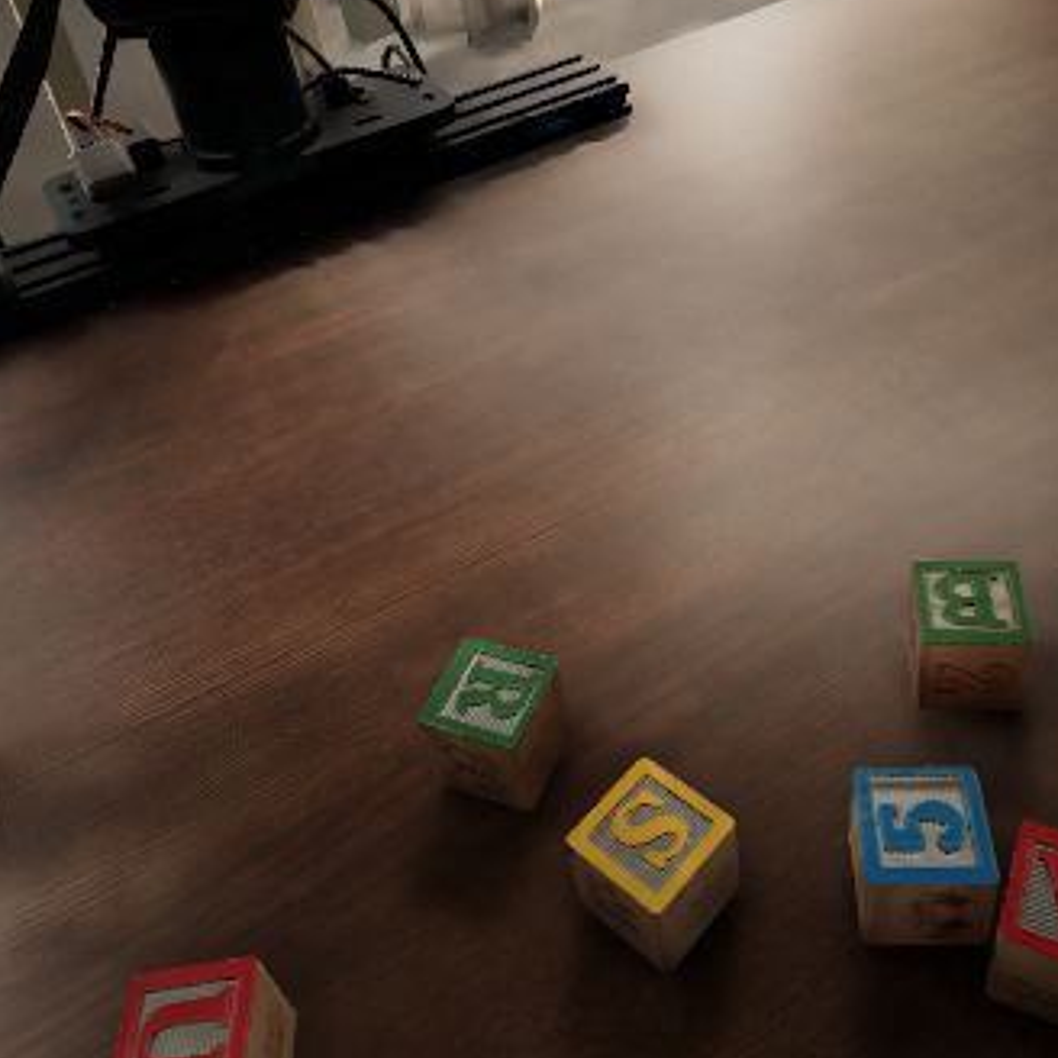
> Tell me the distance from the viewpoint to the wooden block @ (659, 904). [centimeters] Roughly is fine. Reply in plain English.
The wooden block @ (659, 904) sits about 26cm away.
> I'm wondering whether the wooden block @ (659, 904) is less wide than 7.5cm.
yes
